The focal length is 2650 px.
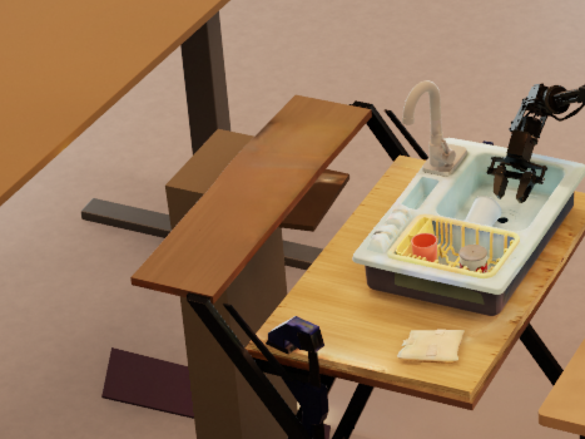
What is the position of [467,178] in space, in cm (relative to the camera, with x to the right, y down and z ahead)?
(29.9, -6.9, 452.6)

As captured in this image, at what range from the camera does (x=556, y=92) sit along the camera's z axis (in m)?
4.431

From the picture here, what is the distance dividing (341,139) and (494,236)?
400mm

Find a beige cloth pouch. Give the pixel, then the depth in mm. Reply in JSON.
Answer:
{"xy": [436, 350], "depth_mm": 4208}

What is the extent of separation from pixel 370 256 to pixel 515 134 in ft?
1.149

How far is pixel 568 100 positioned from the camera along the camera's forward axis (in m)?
4.383

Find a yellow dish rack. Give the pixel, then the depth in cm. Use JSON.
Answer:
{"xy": [411, 230], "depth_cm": 436.2}

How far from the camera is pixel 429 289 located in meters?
4.314

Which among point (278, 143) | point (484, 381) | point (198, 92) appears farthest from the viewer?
point (198, 92)

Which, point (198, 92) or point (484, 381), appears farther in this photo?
point (198, 92)

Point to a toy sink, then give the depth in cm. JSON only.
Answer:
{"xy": [467, 166], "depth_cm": 452.2}

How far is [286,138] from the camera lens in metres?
4.642

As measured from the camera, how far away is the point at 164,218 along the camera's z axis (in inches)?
232.90

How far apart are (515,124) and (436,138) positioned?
139 mm

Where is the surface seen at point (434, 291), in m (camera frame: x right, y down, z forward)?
(0.230, 0.117, 4.312)

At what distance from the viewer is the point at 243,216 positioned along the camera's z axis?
14.599 ft

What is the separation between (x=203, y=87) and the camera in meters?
5.599

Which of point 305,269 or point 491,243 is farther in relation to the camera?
point 305,269

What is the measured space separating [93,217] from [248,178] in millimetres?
1464

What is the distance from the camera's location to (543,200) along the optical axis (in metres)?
4.522
